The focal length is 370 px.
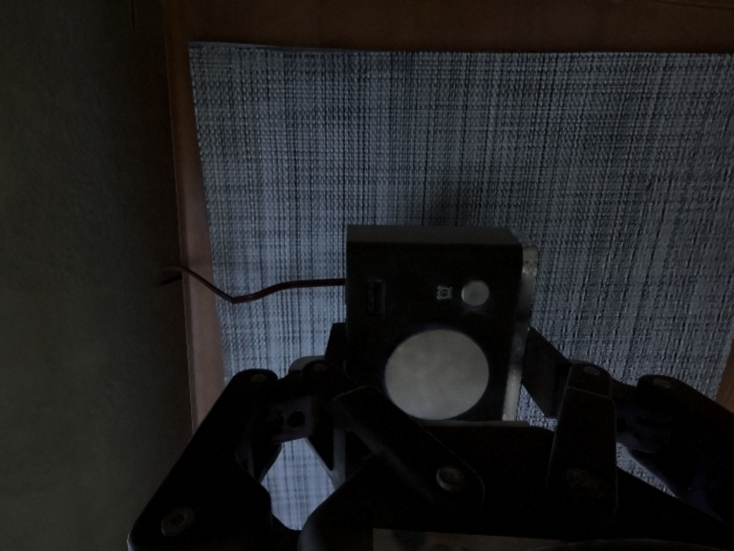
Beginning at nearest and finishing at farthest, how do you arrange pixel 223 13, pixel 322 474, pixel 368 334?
pixel 368 334
pixel 223 13
pixel 322 474

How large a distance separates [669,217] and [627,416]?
6.51 inches

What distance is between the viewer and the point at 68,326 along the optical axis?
24.1 centimetres

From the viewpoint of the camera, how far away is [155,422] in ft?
1.183

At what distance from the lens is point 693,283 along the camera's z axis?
229 millimetres

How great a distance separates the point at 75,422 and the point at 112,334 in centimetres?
6.4

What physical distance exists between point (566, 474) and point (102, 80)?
1.096 feet

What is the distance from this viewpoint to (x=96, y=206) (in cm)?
25.7

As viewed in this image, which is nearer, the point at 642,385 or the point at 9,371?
the point at 642,385

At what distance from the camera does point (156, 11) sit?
308mm

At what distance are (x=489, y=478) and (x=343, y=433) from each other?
0.036m

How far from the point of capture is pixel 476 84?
19.8 cm

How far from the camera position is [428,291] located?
133mm

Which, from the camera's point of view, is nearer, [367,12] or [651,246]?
[367,12]

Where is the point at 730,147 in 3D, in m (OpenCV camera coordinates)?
(0.204, -0.072, 0.207)

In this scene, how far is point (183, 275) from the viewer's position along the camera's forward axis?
23.1 cm

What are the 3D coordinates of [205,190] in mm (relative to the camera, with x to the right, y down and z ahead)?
(-94, -49, 214)
